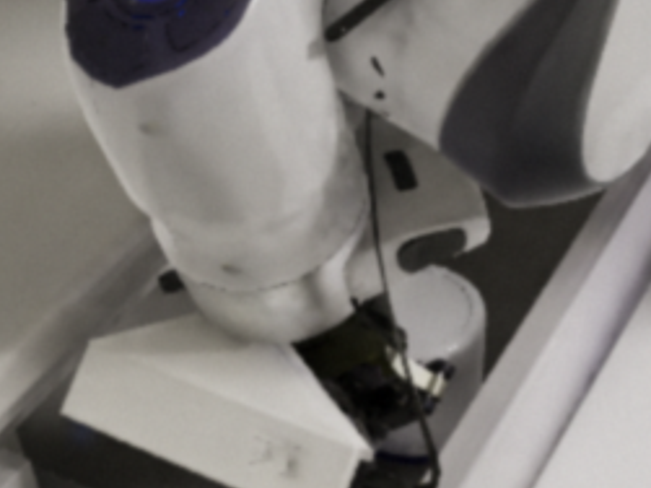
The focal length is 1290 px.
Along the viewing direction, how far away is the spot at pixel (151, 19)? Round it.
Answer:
about 16 in
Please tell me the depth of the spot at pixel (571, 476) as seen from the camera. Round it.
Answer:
about 27 in
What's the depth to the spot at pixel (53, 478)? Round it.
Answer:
about 26 in
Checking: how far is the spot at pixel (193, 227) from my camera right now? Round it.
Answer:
about 19 in
